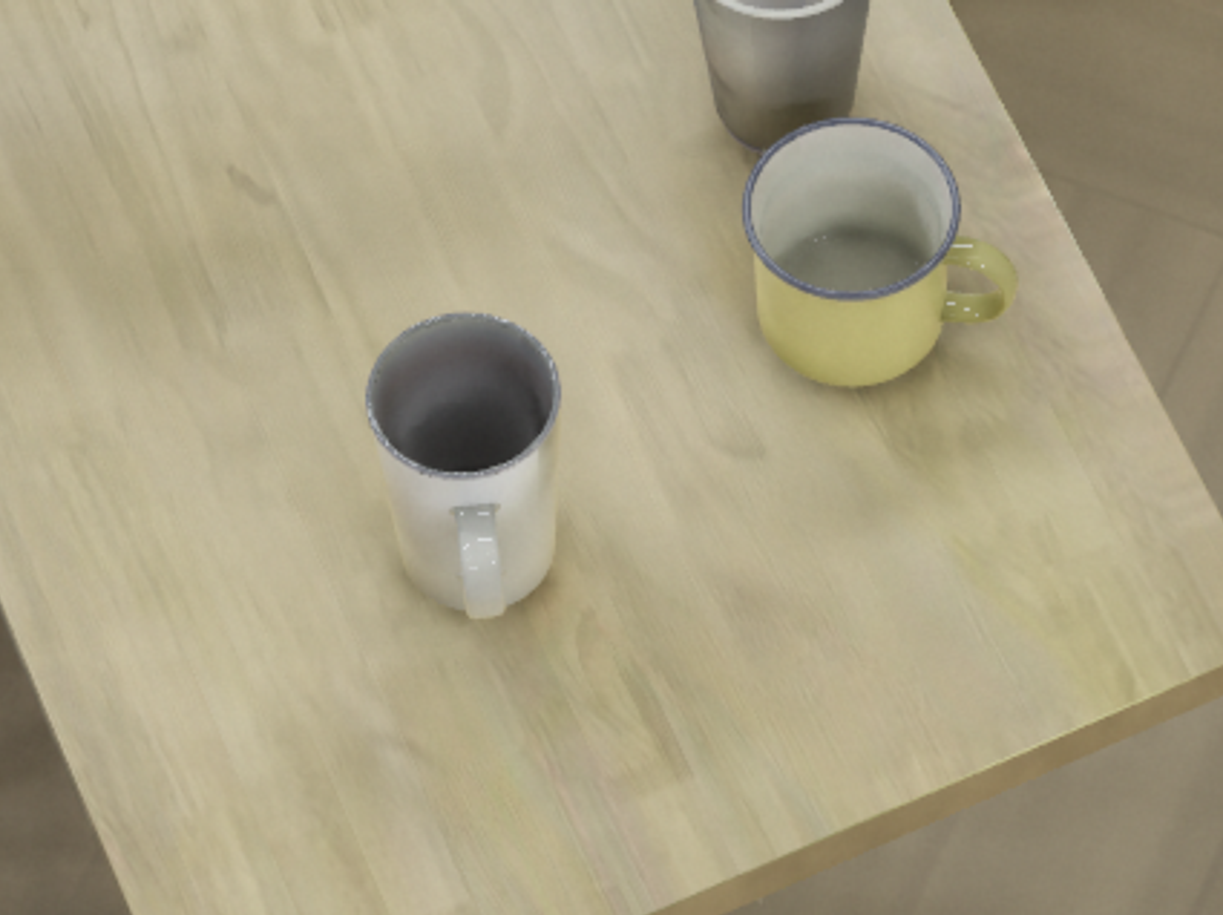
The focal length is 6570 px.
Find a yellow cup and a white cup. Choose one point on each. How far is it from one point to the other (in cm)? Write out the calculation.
Yellow cup: at (870, 225), depth ≈ 298.1 cm
White cup: at (433, 404), depth ≈ 287.3 cm
Difference across the image ≈ 21.2 cm
Depth difference = 298.1 - 287.3 = 10.8 cm
Straight-line distance = √(difference across the image² + depth difference²) = √(21.2² + 10.8²) = 23.8 cm
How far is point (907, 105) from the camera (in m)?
3.03
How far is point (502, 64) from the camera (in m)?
3.05
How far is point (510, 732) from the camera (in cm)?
286.9
